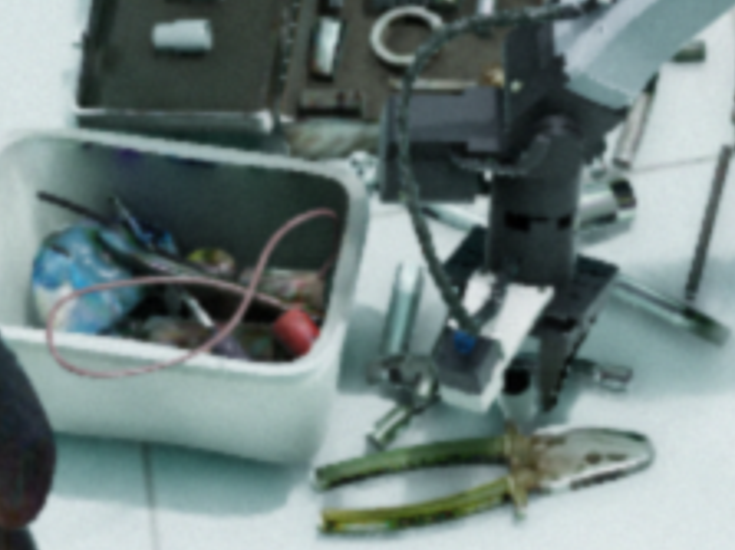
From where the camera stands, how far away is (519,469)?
304.1 cm

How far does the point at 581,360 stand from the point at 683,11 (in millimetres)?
348

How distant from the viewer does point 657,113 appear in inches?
126.20

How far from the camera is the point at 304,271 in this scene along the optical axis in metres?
3.12

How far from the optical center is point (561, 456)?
119.92 inches

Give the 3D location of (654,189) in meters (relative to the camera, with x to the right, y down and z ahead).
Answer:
(0.191, -0.057, 3.171)

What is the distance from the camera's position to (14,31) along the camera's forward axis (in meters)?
3.32

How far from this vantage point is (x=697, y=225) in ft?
10.33

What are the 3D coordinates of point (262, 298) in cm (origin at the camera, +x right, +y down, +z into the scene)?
(-6.8, 1.5, 305.4)

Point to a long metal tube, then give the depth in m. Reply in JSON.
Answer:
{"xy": [716, 334], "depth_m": 3.081}

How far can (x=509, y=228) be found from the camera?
9.735ft

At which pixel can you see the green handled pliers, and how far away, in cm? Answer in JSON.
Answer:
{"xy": [588, 452], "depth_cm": 304.5}

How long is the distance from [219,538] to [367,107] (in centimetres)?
34.7

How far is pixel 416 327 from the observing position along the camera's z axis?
3132 mm

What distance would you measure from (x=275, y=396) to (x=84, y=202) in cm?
23.2
